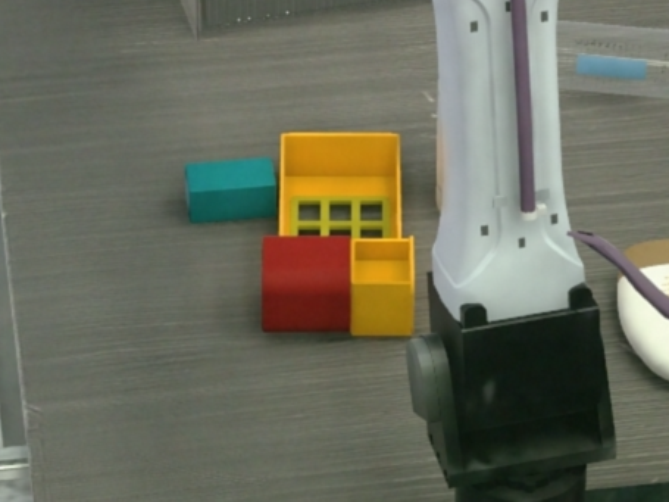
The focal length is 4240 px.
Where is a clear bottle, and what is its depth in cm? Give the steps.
Position in the image: (634, 74)
Edge pixels: (616, 94), (622, 26)
Size in pixels = √((622 - 616)² + (94 - 26)²) = 68 px
Real size ≈ 3.7 cm
Depth = focal length × real size / size in pixels = 4240 × 3.7 / 68 = 230.7 cm
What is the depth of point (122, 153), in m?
2.313
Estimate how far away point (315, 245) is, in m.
2.187
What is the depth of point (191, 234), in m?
2.258
